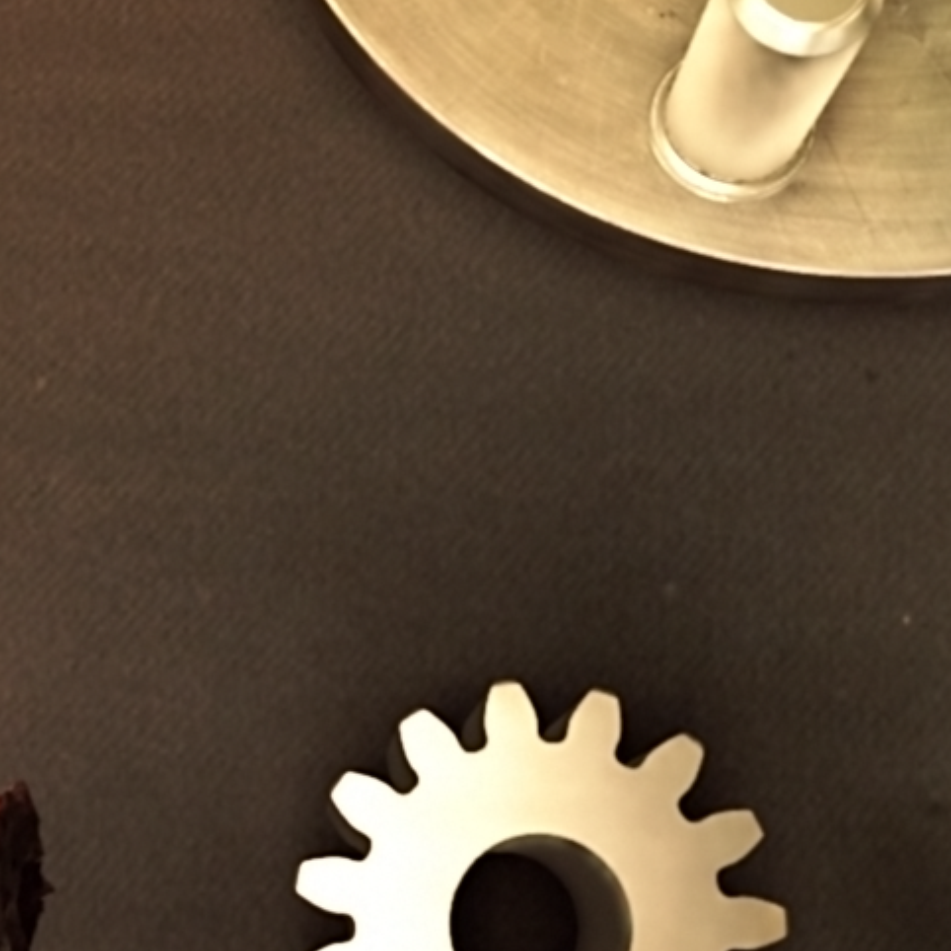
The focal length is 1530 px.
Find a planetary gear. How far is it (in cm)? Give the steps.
Position in the image: (612, 809)
Endpoints: (349, 933), (787, 933)
Apparent size = 787 − 349 = 438 px
Real size ≈ 3.7 cm
Distance = focal length × real size / apparent size = 1530 × 3.7 / 438 = 12.9 cm
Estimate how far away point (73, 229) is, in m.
0.169
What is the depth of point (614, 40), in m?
0.164
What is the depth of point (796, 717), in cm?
15.8
